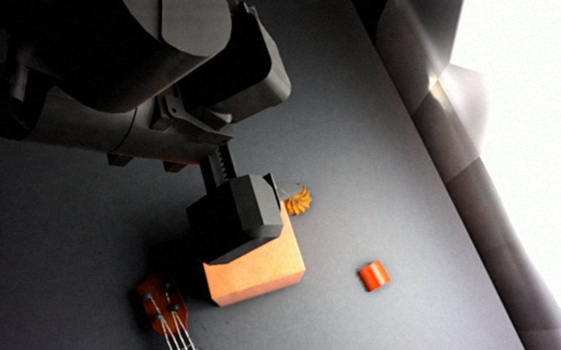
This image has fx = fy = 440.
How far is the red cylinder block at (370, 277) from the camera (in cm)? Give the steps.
Physical span ≈ 3.2 cm
Edges: (362, 282), (384, 269)
Span in the image = √((384 − 362)² + (282 − 269)²) = 26 px
Distance from the camera = focal length × physical span ÷ span in the image = 440 × 3.2 ÷ 26 = 54.2 cm
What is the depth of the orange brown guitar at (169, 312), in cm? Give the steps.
Physical span ≈ 4.2 cm
Edges: (150, 321), (185, 306)
Span in the image = √((185 − 150)² + (321 − 306)²) = 38 px
Distance from the camera = focal length × physical span ÷ span in the image = 440 × 4.2 ÷ 38 = 48.6 cm
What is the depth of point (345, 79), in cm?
66.2
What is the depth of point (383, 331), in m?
0.535
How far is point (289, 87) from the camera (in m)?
0.262
